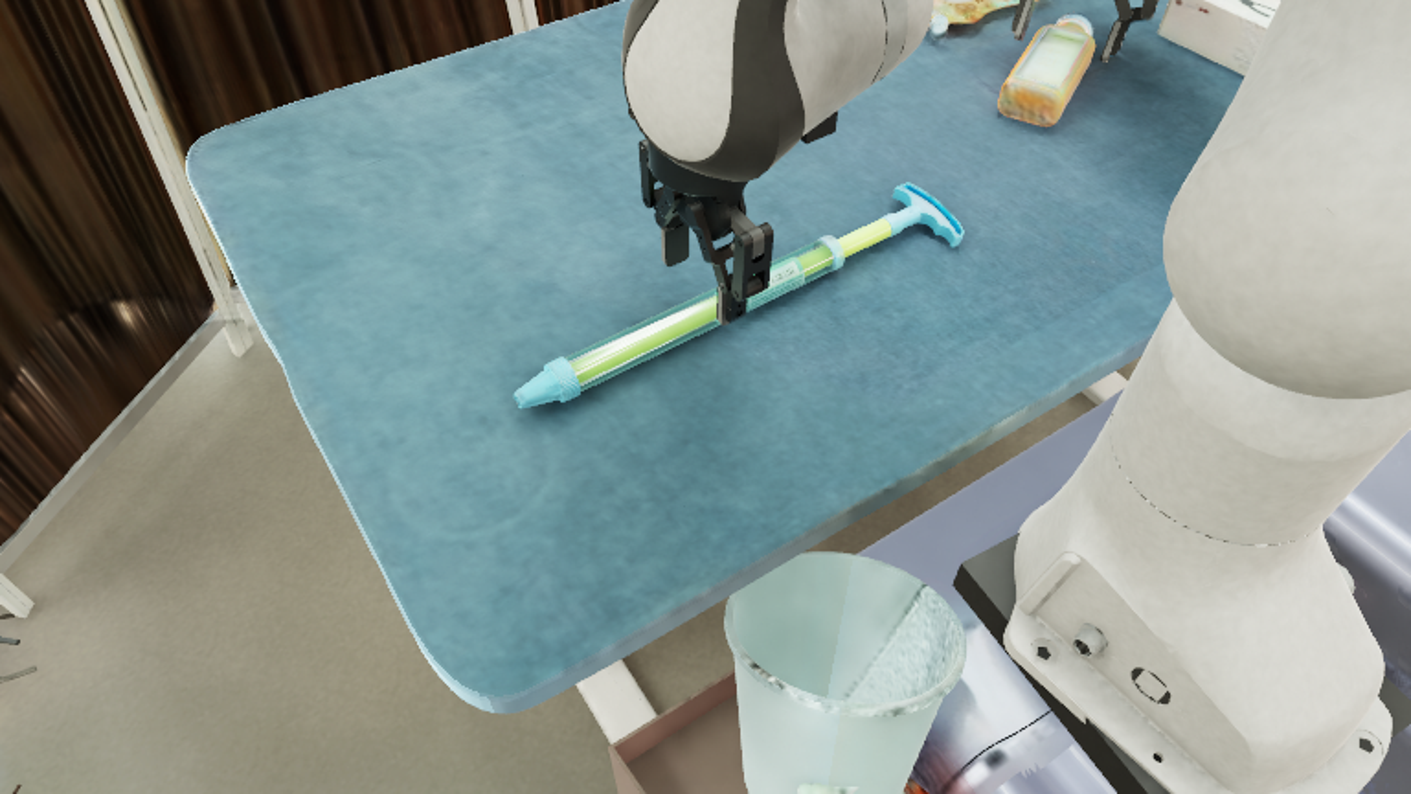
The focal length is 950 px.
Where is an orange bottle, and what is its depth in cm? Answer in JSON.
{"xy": [1022, 90], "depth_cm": 92.8}
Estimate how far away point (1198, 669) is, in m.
0.48
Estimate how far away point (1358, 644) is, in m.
0.49
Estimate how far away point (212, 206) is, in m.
0.87
